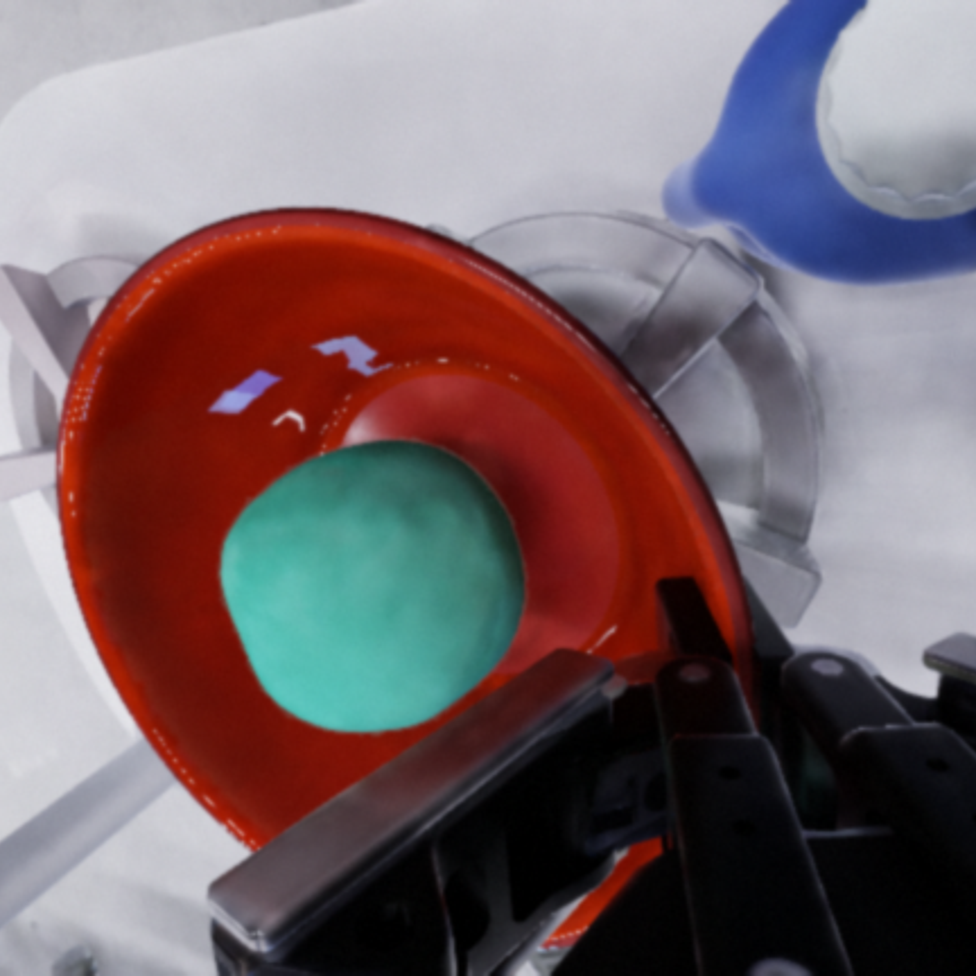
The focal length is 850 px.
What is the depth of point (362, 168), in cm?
24.5
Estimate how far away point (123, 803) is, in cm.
33.3
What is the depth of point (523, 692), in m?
0.111
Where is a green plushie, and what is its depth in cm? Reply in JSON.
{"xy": [351, 561], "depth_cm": 15.9}
